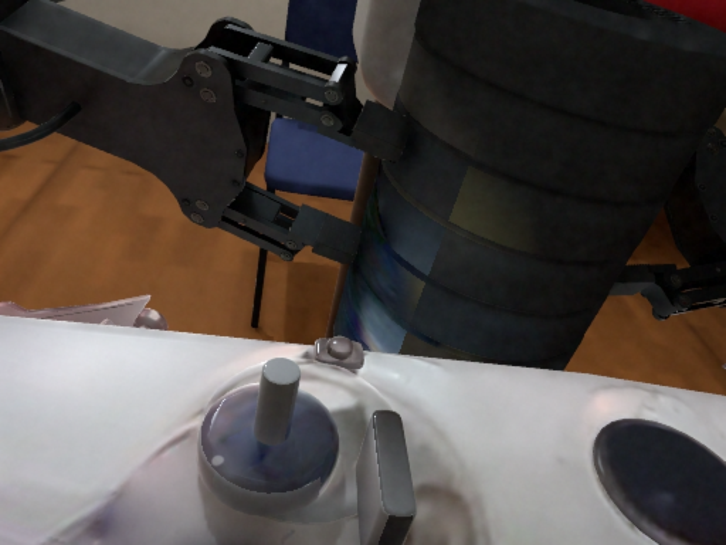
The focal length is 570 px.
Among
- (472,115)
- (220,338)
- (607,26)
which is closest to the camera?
(220,338)

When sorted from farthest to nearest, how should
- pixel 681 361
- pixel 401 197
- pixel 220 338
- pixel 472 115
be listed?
1. pixel 681 361
2. pixel 401 197
3. pixel 472 115
4. pixel 220 338

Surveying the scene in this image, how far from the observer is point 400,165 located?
0.706 ft

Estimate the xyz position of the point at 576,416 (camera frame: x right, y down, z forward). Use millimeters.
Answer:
(42, 29, 114)

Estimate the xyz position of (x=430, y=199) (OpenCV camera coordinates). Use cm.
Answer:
(2.4, -2.6, 20.5)

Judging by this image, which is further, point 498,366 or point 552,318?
point 552,318

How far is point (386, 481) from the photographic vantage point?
0.076 metres

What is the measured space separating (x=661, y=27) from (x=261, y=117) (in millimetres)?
140

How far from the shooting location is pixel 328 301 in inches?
70.12

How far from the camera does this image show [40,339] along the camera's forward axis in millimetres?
103

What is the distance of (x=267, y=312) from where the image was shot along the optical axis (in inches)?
66.15

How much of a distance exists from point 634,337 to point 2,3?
2067mm

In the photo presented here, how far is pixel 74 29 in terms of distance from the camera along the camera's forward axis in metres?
0.211

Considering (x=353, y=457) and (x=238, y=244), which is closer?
(x=353, y=457)

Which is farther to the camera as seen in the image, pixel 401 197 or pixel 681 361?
pixel 681 361

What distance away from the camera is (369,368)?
11.4 centimetres

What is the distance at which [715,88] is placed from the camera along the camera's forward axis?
17.1 cm

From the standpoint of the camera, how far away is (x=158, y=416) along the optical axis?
0.095 m

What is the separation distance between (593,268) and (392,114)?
3.61 inches

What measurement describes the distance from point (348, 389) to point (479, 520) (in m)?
0.031

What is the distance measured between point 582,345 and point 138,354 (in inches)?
75.46

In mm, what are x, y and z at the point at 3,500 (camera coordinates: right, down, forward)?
(-49, 31, 79)

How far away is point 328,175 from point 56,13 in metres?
1.195
